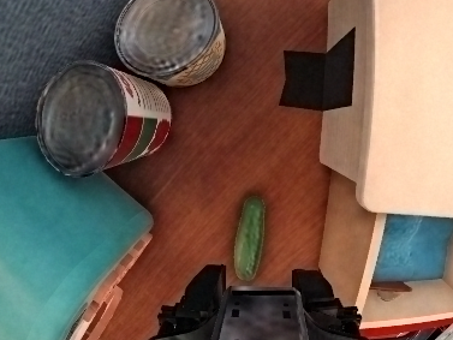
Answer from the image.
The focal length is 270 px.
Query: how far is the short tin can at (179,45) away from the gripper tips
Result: Straight-line range from the fingertips to the short tin can at (179,45): 147mm.
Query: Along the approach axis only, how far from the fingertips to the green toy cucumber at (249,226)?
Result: Moving straight along its axis, the tool tip reaches the level of the green toy cucumber at (249,226) after 44mm.
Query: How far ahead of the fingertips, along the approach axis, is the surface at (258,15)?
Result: Projected onto the approach axis, the distance from the fingertips to the surface at (258,15) comes to 67mm.
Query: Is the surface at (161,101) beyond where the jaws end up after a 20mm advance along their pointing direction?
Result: Yes.
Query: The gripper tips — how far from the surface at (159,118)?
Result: Measured at the fingertips, my distance to the surface at (159,118) is 121mm.
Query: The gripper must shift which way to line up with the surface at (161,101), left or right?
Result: The lateral correction needed for the surface at (161,101) is to the left.
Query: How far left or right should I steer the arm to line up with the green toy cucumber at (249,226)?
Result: The off-center distance of the green toy cucumber at (249,226) from the gripper centerline is 6mm left.
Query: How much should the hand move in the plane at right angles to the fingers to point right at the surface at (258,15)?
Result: The gripper is lined up with the surface at (258,15) once it moves 1mm right and 177mm up.
